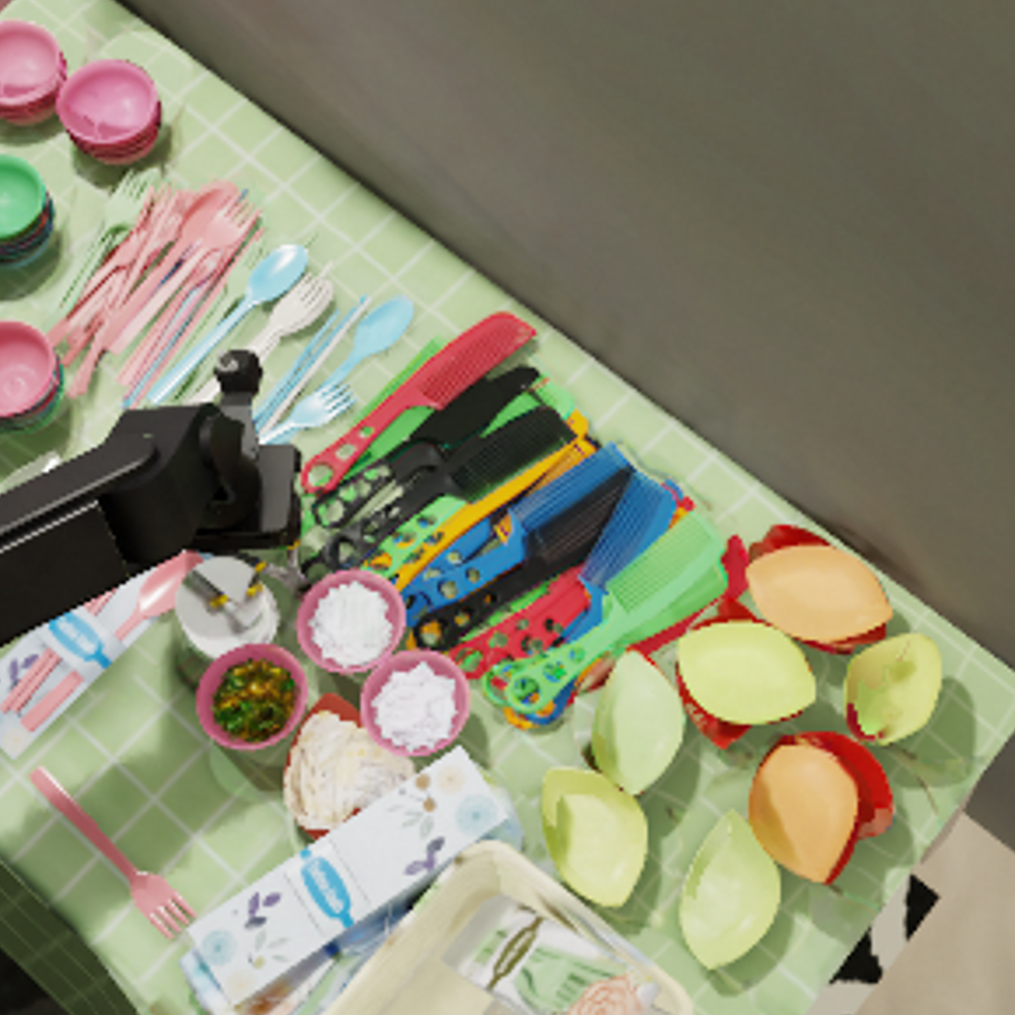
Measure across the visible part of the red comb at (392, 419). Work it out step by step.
Real span: about 21.1 cm
Endpoints: (304, 492), (517, 318)
Apparent span = sqrt((517 - 304)^2 + (492 - 318)^2) = 275 px
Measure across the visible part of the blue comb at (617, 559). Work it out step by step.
Real span: about 13.7 cm
Endpoints: (570, 643), (659, 486)
Apparent span = sqrt((659 - 570)^2 + (643 - 486)^2) = 180 px
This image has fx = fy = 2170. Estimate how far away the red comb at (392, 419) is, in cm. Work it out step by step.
Distance = focal length * real span / apparent span = 2170 * 21.1 / 275 = 166.5 cm
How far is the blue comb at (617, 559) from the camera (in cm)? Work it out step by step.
Distance = focal length * real span / apparent span = 2170 * 13.7 / 180 = 165.2 cm
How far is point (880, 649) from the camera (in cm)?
159.1
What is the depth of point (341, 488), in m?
1.651
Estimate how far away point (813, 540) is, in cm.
163.0
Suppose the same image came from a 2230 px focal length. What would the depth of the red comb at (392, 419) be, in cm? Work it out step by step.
Distance = focal length * real span / apparent span = 2230 * 21.1 / 275 = 171.1 cm
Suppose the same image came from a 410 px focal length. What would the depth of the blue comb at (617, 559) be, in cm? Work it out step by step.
Distance = focal length * real span / apparent span = 410 * 13.7 / 180 = 31.2 cm
